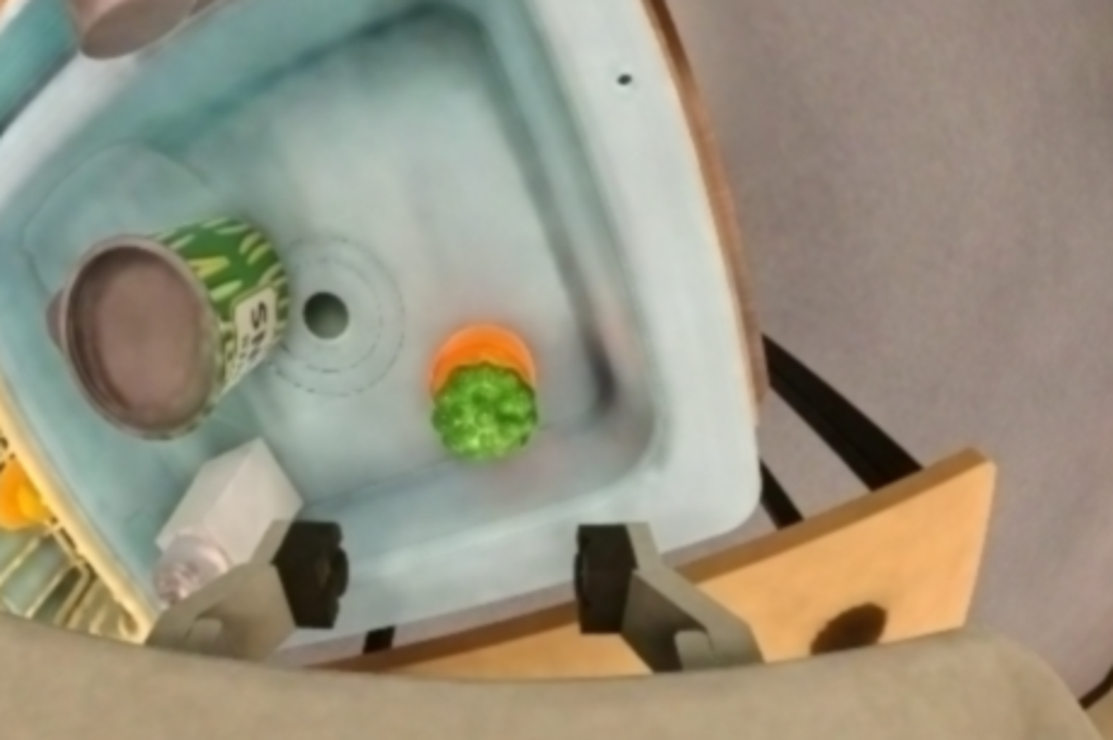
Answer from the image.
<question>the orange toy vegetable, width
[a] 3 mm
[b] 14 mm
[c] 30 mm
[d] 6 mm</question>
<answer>[c]</answer>
